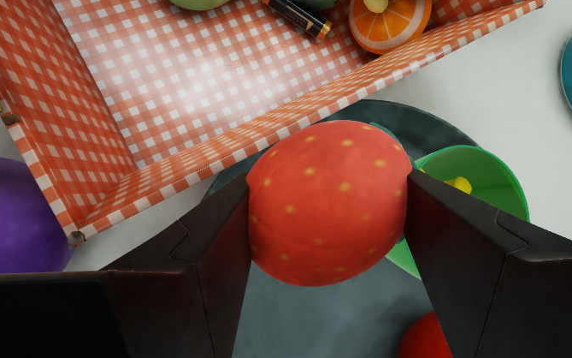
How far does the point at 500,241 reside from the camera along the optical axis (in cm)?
6.4

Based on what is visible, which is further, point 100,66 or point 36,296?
point 100,66

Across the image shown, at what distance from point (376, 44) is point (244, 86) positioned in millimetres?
96

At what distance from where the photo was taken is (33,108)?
0.151m

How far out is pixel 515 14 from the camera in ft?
0.629

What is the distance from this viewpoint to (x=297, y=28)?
0.860ft

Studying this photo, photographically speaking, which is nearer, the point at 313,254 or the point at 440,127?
the point at 313,254

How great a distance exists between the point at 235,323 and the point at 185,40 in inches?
8.10

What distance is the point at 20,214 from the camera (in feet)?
0.563

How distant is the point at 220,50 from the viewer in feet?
0.812

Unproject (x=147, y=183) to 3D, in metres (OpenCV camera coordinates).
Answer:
(-0.060, 0.002, 0.162)

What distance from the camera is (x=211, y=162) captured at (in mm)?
152

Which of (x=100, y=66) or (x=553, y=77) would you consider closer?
(x=100, y=66)

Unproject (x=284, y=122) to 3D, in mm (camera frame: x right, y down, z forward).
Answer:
(-1, -25, 166)

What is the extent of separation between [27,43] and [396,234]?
0.595ft

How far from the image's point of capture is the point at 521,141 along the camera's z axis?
30.8cm

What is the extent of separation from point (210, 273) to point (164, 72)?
19.9 centimetres
